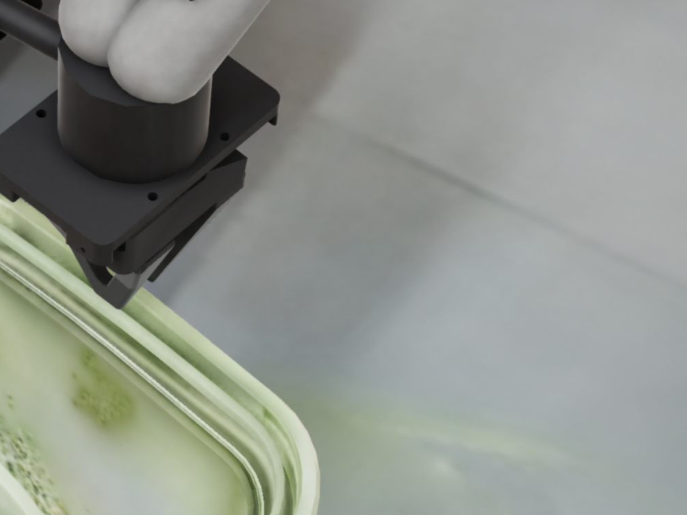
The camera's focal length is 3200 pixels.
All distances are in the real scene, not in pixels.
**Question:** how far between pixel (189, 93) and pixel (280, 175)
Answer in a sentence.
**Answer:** Pixel (189, 93) and pixel (280, 175) are 0.43 metres apart.

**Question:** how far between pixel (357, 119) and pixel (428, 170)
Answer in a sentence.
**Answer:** Pixel (357, 119) and pixel (428, 170) are 0.05 metres apart.

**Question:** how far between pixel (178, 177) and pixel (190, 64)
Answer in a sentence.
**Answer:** Pixel (178, 177) and pixel (190, 64) are 0.06 metres apart.

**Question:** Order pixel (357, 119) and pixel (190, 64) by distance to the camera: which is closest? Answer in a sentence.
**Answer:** Of the two, pixel (357, 119) and pixel (190, 64), the one nearest the camera is pixel (190, 64).

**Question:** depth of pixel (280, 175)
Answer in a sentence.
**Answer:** The distance between the lens and pixel (280, 175) is 1.59 metres.

